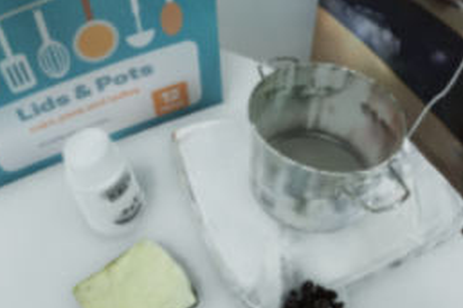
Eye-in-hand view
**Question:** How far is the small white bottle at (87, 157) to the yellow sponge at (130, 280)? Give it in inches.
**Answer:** 2.9

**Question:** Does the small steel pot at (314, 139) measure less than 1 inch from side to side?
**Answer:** no

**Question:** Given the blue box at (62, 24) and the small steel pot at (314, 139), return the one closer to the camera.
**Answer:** blue box

